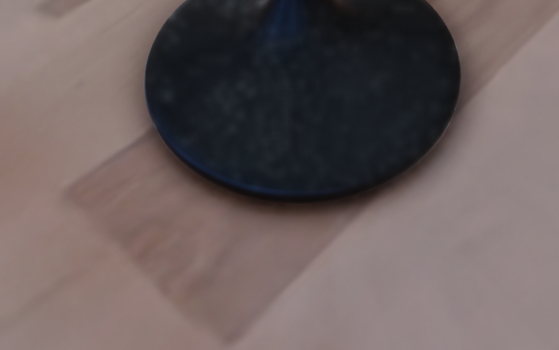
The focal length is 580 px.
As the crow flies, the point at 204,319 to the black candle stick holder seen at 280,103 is 1.6 in.
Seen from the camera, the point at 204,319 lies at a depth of 4.1 in.
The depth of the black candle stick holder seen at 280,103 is 4.4 in.
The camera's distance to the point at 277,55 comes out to 4.5 in.
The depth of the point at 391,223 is 4.3 in.
